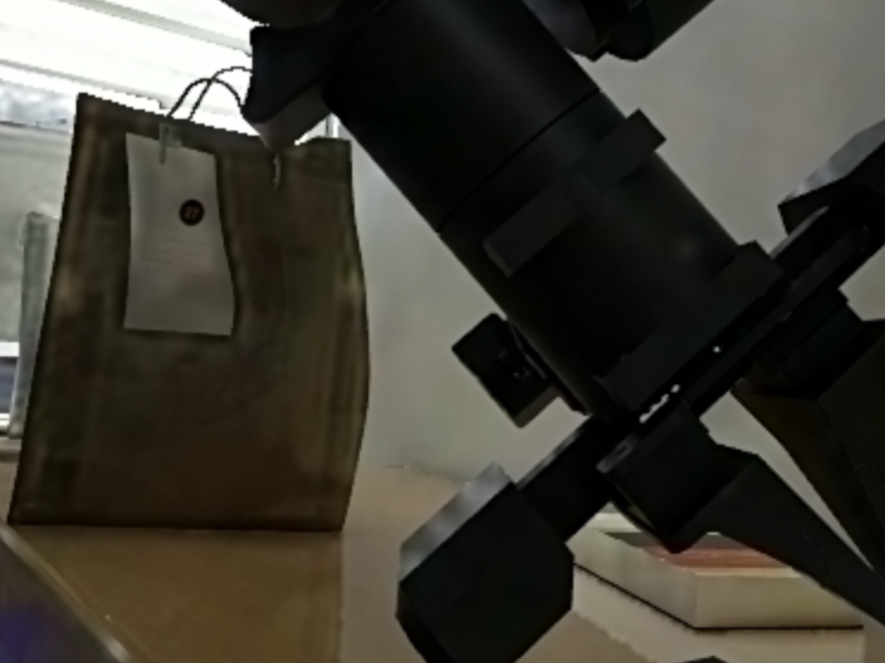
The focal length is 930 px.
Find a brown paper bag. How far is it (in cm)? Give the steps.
Position in the image: (170, 288)
Endpoints: (50, 282), (368, 334)
Size in pixels = sqrt((368 - 50)^2 + (334 - 282)^2) = 322 px
Actual size: about 24.6 cm
Depth = focal length * actual size / size in pixels = 930 * 24.6 / 322 = 71.0 cm
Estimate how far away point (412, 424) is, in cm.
127.0
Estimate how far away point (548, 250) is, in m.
0.217
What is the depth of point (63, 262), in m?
0.704
